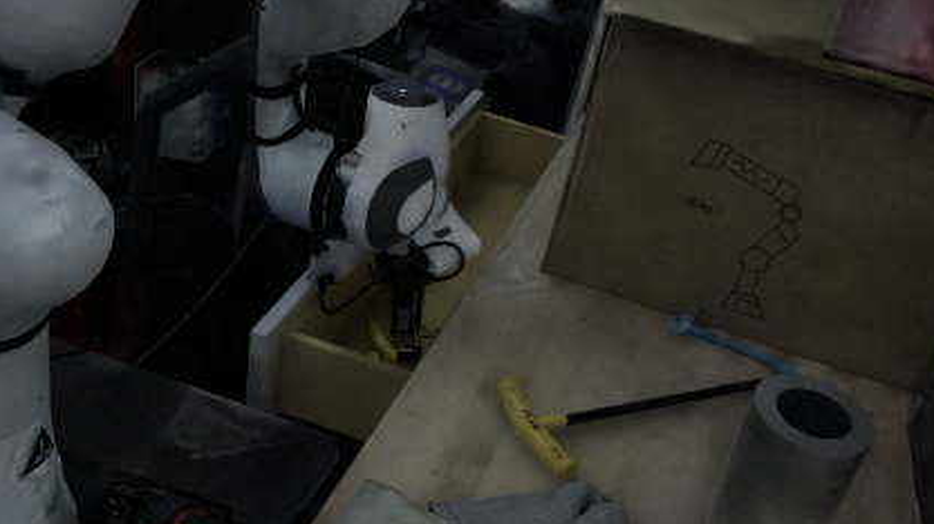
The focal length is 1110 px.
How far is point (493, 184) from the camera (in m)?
1.790
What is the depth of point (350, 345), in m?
1.369
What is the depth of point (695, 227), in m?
1.197
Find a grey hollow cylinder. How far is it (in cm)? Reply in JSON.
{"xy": [787, 469], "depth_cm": 87.3}
